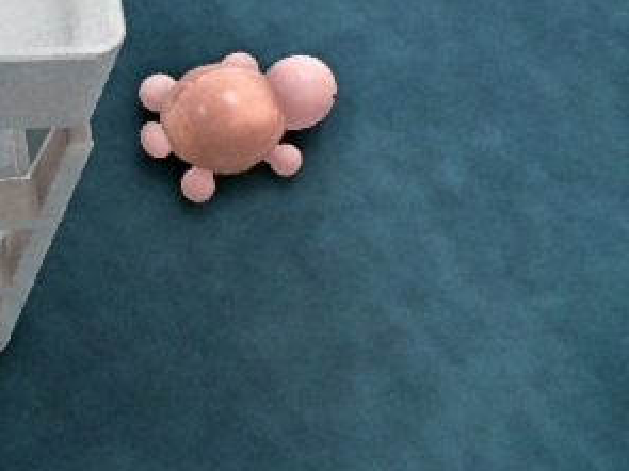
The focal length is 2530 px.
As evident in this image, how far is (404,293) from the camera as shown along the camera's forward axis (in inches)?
41.75

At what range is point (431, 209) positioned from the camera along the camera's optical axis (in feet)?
3.544

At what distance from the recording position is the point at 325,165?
42.33 inches

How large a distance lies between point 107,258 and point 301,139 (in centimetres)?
10.4

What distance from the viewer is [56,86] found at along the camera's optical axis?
0.803 m

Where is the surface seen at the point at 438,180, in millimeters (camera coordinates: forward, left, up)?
(1087, -53, 24)

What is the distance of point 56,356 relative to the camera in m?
1.007

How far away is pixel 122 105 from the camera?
3.480ft

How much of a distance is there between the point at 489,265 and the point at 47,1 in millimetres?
295

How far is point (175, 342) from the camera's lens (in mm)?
1024

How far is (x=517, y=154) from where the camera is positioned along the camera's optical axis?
43.41 inches

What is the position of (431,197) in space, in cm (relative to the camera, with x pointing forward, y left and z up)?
(108.3, -5.0, 1.6)

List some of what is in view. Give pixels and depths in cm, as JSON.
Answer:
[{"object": "turtle toy", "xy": [205, 133], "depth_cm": 103.7}]
